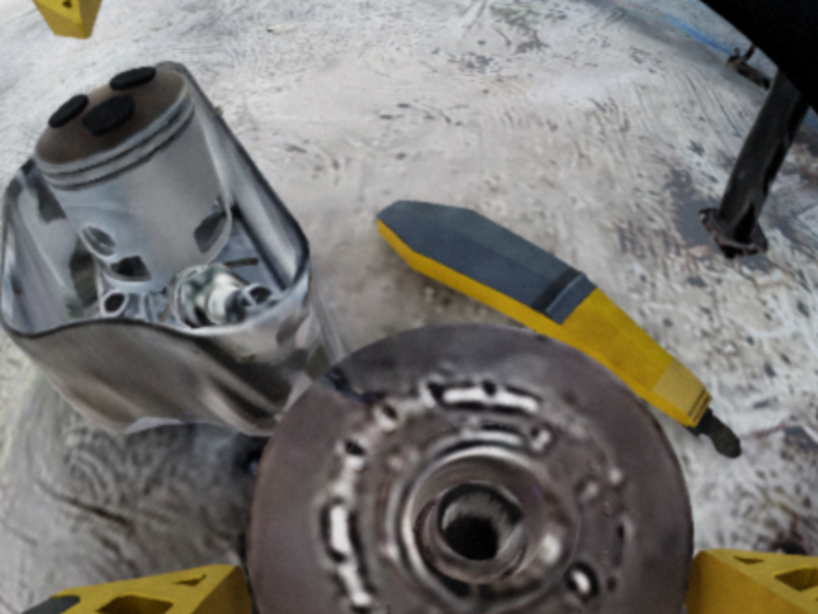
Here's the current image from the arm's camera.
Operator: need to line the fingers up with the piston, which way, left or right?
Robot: Left.
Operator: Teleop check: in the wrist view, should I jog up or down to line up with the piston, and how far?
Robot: Up 7.3 cm.
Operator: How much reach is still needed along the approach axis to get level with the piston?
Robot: 6.4 cm.
